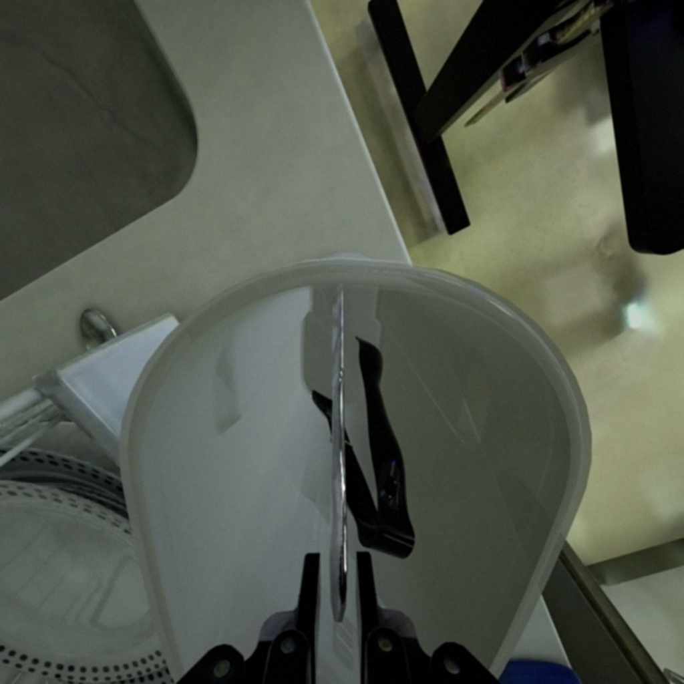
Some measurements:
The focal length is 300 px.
Which lies at the greater depth: pixel (3, 61) or the black utensil seen at (394, 518)? Use a full sentence.
Out of pixel (3, 61) and the black utensil seen at (394, 518), the one further from the camera is pixel (3, 61).

Which lies at the greater depth: pixel (138, 319) or the table knife seen at (338, 499)? Use a full sentence.
Out of pixel (138, 319) and the table knife seen at (338, 499), the one further from the camera is pixel (138, 319).

Which lies at the greater depth: pixel (310, 38) or pixel (528, 656)? Use a full sentence.
Out of pixel (310, 38) and pixel (528, 656), the one further from the camera is pixel (528, 656).

